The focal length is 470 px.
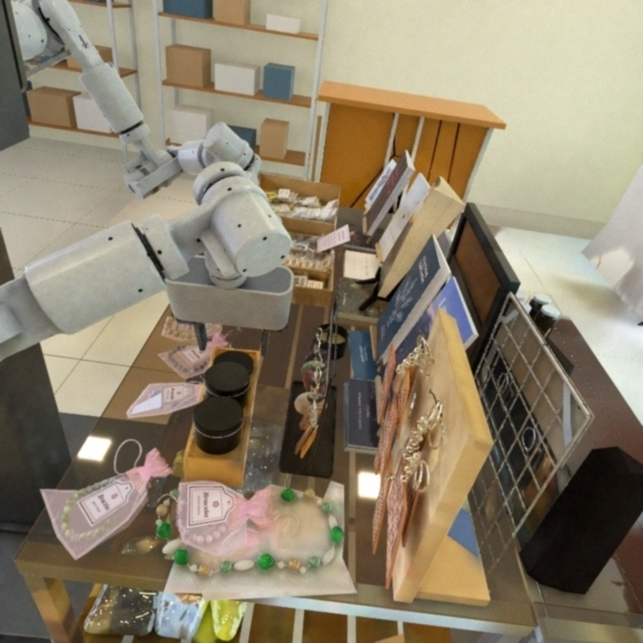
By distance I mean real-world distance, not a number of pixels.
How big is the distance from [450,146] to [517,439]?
180.7cm

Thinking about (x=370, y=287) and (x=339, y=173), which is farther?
(x=339, y=173)

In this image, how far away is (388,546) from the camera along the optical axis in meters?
0.497

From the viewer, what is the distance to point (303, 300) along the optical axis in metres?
1.024

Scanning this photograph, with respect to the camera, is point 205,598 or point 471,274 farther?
point 471,274

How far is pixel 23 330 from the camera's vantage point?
1.345 ft

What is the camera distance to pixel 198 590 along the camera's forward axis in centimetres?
52.6

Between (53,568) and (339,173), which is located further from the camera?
(339,173)

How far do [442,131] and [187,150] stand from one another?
5.068 ft

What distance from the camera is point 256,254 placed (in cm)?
42.4

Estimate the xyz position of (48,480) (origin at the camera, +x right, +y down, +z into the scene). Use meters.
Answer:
(-0.612, 0.356, 1.050)

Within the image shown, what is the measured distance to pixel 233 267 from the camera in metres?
0.422

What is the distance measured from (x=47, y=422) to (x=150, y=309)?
4.558ft

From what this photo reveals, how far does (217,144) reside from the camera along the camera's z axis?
0.870m

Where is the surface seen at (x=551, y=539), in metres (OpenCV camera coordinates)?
(0.418, 0.396, 0.849)

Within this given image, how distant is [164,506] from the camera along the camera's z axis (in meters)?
0.588

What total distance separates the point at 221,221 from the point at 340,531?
0.406 metres
